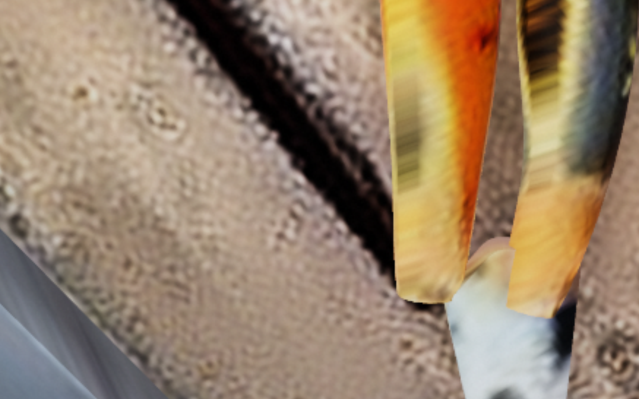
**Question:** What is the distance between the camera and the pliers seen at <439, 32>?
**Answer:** about 0.18 metres

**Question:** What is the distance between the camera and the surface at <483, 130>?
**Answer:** about 0.19 metres

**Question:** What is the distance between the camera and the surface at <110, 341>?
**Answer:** about 0.22 metres

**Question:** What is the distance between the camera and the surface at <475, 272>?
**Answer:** about 0.20 metres

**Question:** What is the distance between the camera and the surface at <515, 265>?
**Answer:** about 0.19 metres

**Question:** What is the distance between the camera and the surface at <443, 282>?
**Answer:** about 0.20 metres

